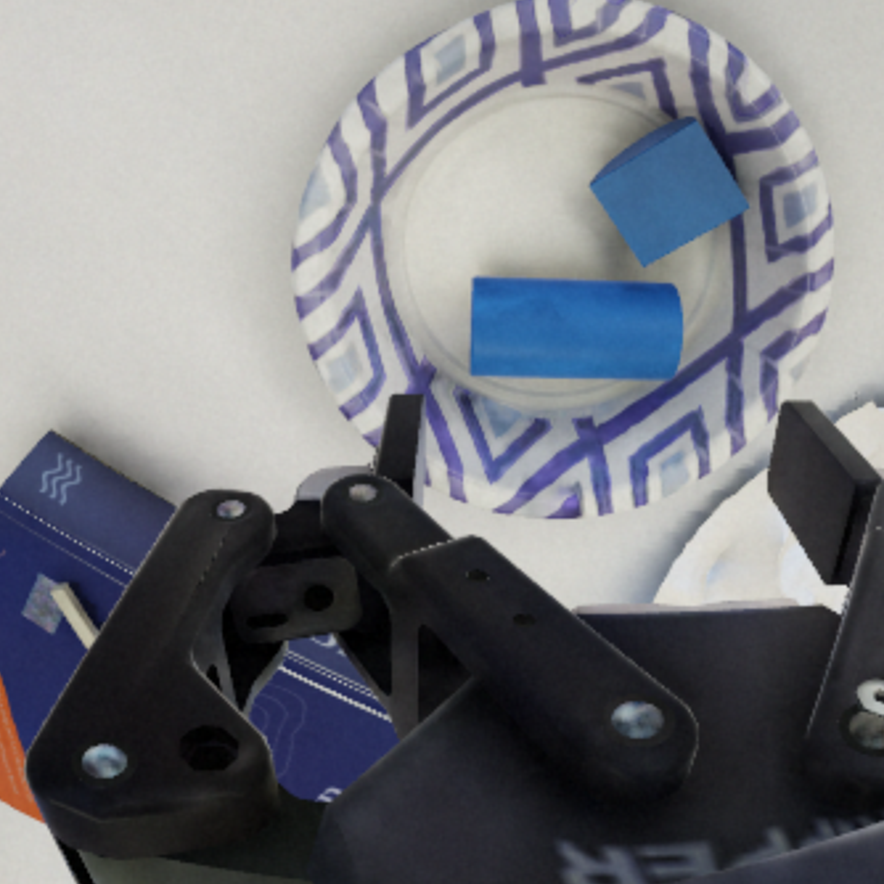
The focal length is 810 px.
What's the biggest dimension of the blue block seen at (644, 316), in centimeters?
About 6.0 centimeters.

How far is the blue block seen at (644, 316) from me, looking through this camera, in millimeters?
About 224 millimeters.

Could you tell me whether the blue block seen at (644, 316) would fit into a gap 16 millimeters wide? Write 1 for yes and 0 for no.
0

